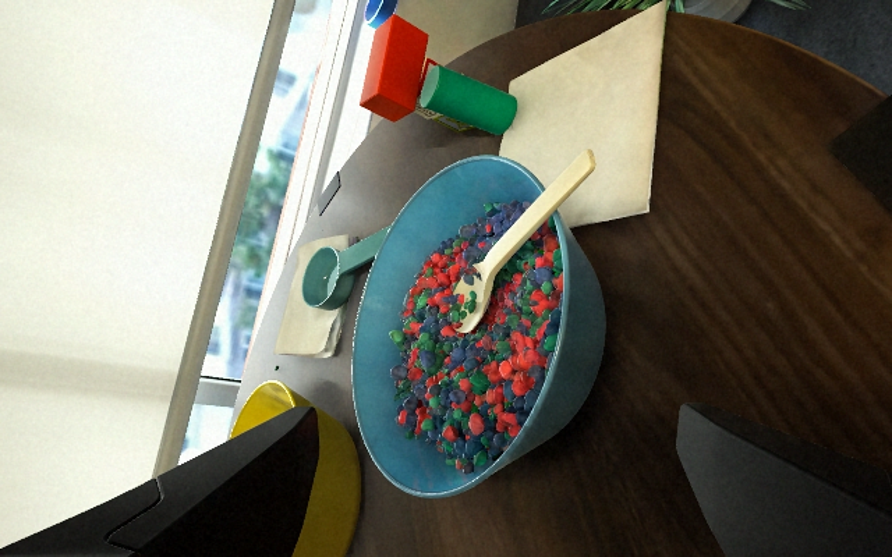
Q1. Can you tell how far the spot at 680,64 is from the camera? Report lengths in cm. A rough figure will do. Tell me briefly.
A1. 28 cm from the camera.

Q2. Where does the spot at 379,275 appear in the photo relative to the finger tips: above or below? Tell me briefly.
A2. In the photo, the spot at 379,275 is above the finger tips.

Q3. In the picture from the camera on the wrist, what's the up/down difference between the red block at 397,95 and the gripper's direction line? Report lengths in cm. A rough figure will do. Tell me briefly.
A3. Just 8 cm up.

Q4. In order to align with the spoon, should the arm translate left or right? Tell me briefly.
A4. Going by the photo, right.

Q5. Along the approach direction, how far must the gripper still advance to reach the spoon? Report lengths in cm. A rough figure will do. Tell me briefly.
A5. Around 14 cm to go.

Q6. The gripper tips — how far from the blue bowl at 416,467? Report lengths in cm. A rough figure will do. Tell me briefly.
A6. approx 20 cm

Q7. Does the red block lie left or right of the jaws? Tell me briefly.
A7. My answer: left.

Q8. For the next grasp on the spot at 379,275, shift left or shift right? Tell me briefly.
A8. Pretty sure it's left.

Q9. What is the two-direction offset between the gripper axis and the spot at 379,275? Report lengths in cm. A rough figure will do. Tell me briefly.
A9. Move the gripper 5 cm left and 3 cm down.

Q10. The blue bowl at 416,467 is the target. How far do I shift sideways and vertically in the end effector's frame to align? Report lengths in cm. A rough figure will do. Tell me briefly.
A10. Move the gripper 3 cm left and 11 cm down.

